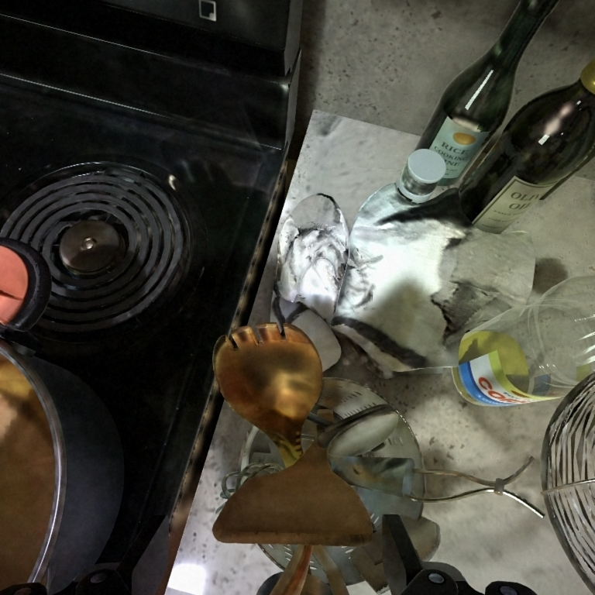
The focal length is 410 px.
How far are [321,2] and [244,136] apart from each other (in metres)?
0.163

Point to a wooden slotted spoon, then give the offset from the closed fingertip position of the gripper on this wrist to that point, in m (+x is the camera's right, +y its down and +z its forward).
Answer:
(263, 397), offset (-0.012, -0.037, 0.072)

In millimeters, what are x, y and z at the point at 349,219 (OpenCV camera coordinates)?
(68, -101, 530)

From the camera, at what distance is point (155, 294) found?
1.380 ft

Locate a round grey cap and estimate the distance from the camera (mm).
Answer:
(424, 160), 445 mm

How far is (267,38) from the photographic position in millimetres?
348

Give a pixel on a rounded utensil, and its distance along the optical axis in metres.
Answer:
(352, 438), 0.263 metres

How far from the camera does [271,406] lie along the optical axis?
0.255 meters

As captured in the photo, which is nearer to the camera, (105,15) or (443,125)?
(105,15)

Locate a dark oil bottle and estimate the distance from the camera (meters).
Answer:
[507,188], 0.417 meters

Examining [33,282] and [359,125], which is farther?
[359,125]

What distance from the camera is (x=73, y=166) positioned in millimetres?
474

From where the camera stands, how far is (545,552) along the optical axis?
1.364 ft

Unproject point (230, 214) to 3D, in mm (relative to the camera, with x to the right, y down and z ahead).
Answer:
(-77, -95, 471)

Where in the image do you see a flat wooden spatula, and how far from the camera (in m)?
(266,500), 0.182 m

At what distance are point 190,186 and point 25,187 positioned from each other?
0.181m

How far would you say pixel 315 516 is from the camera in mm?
165

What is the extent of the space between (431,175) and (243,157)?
218 mm

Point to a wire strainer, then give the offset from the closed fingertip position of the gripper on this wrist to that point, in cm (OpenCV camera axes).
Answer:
(546, 440), offset (15.1, -1.6, 5.7)

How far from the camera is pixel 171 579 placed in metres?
0.384

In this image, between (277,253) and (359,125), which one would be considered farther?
(359,125)

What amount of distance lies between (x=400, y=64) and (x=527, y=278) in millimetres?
295

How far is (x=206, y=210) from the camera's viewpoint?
1.543 ft
